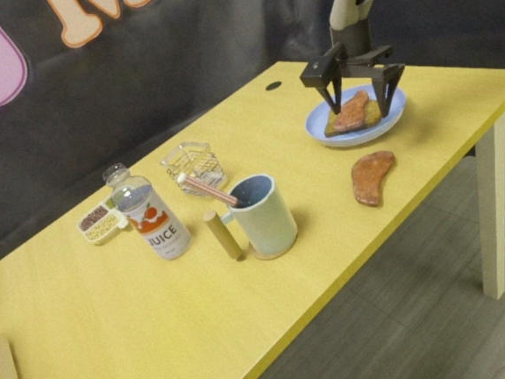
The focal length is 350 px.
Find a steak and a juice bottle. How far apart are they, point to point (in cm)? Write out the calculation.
Steak: pixel (382, 160), depth ≈ 61.1 cm
Juice bottle: pixel (167, 236), depth ≈ 62.6 cm
Difference across the image ≈ 40.1 cm
Depth difference = 62.6 − 61.1 = 1.5 cm
Distance = √(difference across the image² + depth difference²) = √(40.1² + 1.5²) = 40.1 cm
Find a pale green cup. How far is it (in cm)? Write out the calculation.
Location: (266, 210)
Opposite edges: (216, 238), (285, 203)
Size in pixels = √((285 − 216)² + (238 − 203)²) = 77 px
Real size ≈ 11.9 cm
Depth = focal length × real size / size in pixels = 350 × 11.9 / 77 = 54.1 cm
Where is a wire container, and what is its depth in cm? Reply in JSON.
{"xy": [209, 175], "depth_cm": 82.7}
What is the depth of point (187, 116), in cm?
130.3
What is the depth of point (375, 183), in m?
0.574
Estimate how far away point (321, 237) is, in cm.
55.4
